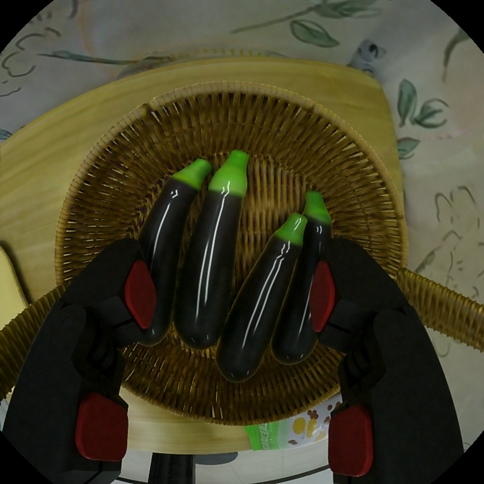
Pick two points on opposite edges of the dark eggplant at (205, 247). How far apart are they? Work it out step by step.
Real size ≈ 3.6 cm
Edge pixels: (187, 244), (236, 254)
Apparent size = √((236 - 187)² + (254 - 244)²) = 50 px
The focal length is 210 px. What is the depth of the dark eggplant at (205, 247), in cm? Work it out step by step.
Depth = focal length · real size / apparent size = 210 · 3.6 / 50 = 15.1 cm
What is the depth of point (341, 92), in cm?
17.6
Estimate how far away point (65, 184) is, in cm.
16.3
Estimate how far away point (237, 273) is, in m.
0.188
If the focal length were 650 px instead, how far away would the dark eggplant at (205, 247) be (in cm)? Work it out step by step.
Depth = focal length · real size / apparent size = 650 · 3.6 / 50 = 46.8 cm
